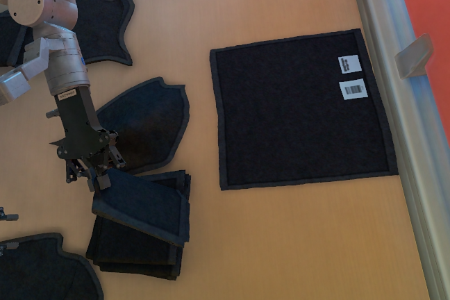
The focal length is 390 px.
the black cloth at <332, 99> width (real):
31 cm
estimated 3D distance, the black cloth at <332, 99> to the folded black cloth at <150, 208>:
41 cm
